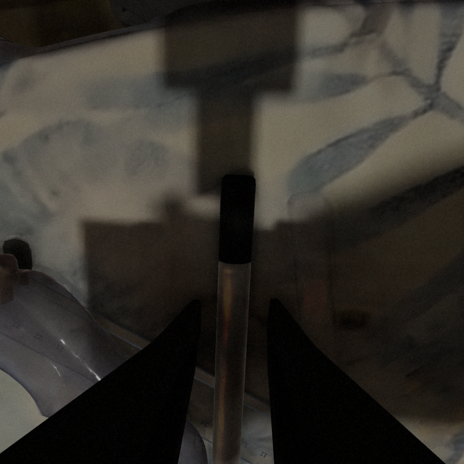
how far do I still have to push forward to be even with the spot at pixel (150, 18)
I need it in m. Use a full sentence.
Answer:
The remaining forward travel before the fingers are even with the spot at pixel (150, 18) is 0.115 metres.
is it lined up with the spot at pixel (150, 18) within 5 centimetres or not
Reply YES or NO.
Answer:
NO
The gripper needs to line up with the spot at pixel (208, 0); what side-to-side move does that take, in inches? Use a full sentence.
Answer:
The off-center distance of the spot at pixel (208, 0) from the gripper centerline is 0.7 inches to the left.
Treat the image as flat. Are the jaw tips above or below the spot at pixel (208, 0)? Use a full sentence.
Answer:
In the image, the jaw tips are below the spot at pixel (208, 0).
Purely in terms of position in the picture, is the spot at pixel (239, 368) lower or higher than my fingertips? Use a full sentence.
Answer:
The spot at pixel (239, 368) is lower in the picture.
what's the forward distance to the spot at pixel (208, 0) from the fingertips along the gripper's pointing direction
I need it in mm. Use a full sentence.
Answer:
The forward distance from the fingertips along the tool axis to the spot at pixel (208, 0) is 104 millimetres.
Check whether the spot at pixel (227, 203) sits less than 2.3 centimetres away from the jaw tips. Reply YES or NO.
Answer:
NO
